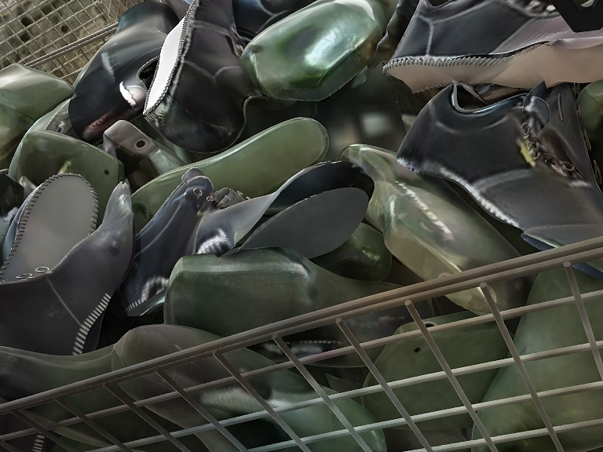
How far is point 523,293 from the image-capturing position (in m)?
0.607

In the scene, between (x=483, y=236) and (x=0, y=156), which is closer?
(x=483, y=236)

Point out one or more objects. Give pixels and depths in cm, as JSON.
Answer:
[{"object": "grey wire basket", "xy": [550, 262], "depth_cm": 40.1}]

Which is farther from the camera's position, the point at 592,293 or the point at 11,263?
the point at 11,263

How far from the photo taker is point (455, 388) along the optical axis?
481 mm

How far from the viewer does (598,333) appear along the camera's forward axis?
1.784 feet

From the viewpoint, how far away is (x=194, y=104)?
0.768 meters

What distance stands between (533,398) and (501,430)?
14.7 cm

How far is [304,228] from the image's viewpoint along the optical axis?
642 mm

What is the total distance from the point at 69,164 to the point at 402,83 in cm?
40.9

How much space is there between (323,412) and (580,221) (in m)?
0.288

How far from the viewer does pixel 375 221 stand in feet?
2.277

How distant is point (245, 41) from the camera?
0.917 m

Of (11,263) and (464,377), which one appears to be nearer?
(464,377)

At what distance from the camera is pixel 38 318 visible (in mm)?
649

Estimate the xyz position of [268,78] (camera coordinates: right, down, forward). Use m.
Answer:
(-0.039, -0.176, 0.793)

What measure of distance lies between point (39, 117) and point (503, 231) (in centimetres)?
74.7

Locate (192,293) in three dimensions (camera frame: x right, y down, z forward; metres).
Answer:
(-0.099, 0.061, 0.606)
